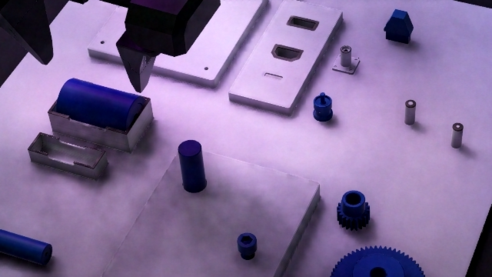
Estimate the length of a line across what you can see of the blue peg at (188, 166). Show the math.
Real span ≈ 1.6 cm
Edges: (180, 168), (203, 164)
Apparent span = √((203 − 180)² + (168 − 164)²) = 23 px
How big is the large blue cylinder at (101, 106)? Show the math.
Real span ≈ 5.9 cm
Edges: (58, 95), (136, 115)
Apparent span = √((136 − 58)² + (115 − 95)²) = 81 px
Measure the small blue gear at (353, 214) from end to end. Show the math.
Real span ≈ 2.6 cm
Edges: (353, 190), (353, 229)
Apparent span = 229 − 190 = 39 px
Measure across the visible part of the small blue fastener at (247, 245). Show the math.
Real span ≈ 1.3 cm
Edges: (237, 247), (257, 245)
Apparent span = √((257 − 237)² + (247 − 245)²) = 20 px
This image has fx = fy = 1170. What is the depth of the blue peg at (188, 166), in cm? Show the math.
Distance = focal length × real span / apparent span = 1170 × 1.6 / 23 = 81.4 cm
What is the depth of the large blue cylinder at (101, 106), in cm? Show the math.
Distance = focal length × real span / apparent span = 1170 × 5.9 / 81 = 85.2 cm
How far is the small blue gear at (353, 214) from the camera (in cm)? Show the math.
Distance = focal length × real span / apparent span = 1170 × 2.6 / 39 = 78.0 cm
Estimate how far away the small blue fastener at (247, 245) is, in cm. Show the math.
Distance = focal length × real span / apparent span = 1170 × 1.3 / 20 = 76.0 cm
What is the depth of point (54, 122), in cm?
86.2
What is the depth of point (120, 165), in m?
0.84
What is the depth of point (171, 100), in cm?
88.6
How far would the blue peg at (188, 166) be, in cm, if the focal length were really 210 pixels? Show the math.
Distance = focal length × real span / apparent span = 210 × 1.6 / 23 = 14.6 cm
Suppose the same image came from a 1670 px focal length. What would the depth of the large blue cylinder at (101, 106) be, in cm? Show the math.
Distance = focal length × real span / apparent span = 1670 × 5.9 / 81 = 121.6 cm
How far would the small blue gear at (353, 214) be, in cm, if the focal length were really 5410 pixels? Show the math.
Distance = focal length × real span / apparent span = 5410 × 2.6 / 39 = 360.7 cm
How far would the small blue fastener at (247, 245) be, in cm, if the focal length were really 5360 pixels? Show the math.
Distance = focal length × real span / apparent span = 5360 × 1.3 / 20 = 348.4 cm
